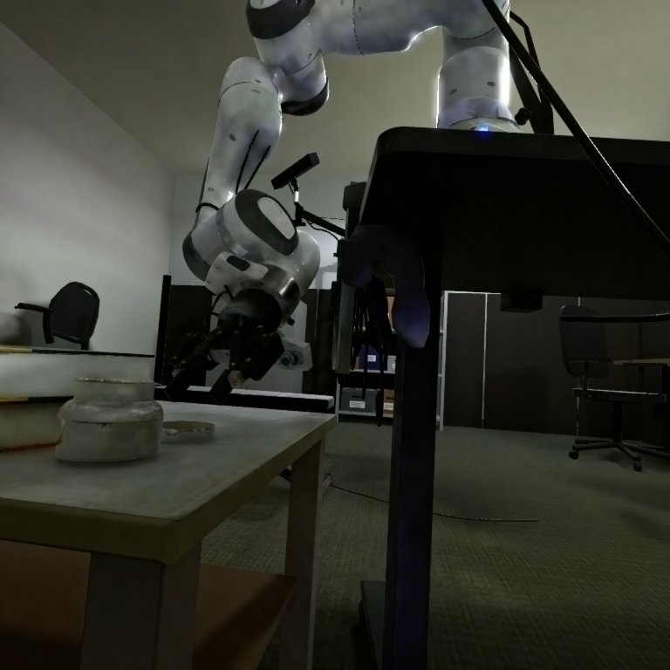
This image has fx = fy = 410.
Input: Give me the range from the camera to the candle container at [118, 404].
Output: 32.8 centimetres
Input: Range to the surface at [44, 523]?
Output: 22.7 centimetres
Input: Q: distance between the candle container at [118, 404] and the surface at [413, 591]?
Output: 48.5 centimetres
